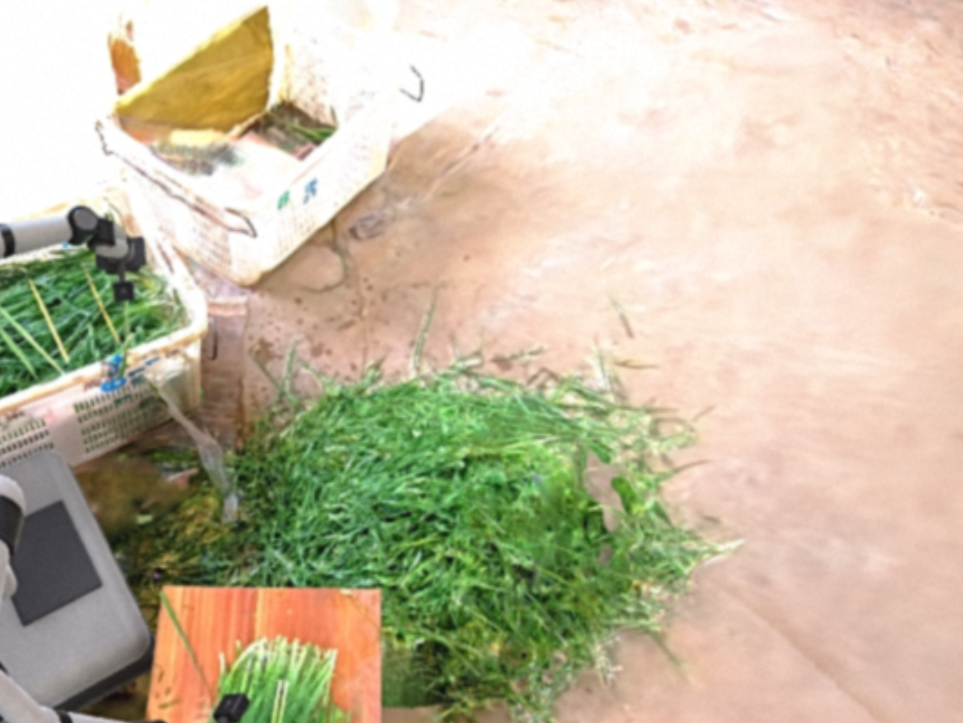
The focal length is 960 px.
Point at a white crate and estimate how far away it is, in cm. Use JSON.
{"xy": [248, 214], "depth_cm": 215.8}
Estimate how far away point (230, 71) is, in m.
2.54
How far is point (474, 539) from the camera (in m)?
1.87
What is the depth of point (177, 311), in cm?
212.7
